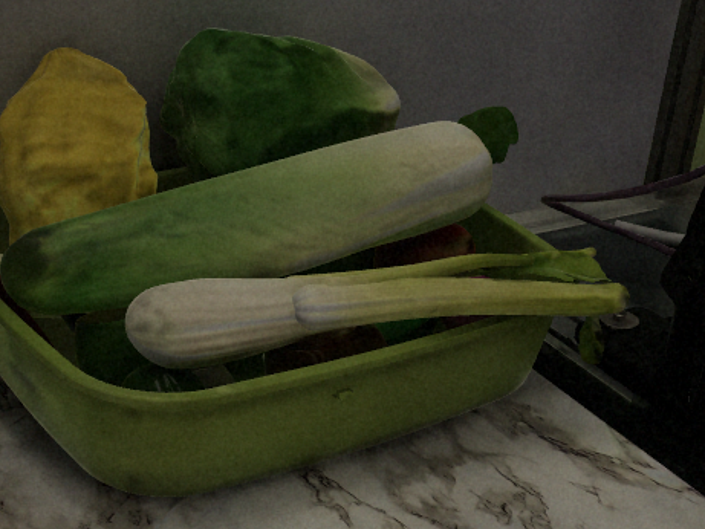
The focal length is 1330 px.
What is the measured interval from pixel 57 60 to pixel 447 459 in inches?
13.36

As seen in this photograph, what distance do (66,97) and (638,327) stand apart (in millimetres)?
417

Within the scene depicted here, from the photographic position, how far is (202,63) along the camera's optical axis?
0.850 meters

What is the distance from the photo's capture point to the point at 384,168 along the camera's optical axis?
81.8 cm

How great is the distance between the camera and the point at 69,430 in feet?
2.426

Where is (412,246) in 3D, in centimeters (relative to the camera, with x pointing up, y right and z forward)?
(1.1, 3.9, 88.0)

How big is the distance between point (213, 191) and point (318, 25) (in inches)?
9.42

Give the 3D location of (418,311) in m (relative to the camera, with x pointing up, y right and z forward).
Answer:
(-0.026, 0.037, 0.755)

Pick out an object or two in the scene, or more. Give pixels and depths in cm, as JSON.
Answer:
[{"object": "green vegetable basket", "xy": [416, 382], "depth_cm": 78.3}, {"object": "celery", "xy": [191, 314], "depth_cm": 70.6}]

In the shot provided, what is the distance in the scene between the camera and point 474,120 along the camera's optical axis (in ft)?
3.026

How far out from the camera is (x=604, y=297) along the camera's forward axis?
2.637 ft

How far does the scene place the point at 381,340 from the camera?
76.8cm

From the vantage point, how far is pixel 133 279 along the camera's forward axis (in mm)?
761

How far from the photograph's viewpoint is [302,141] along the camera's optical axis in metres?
0.854
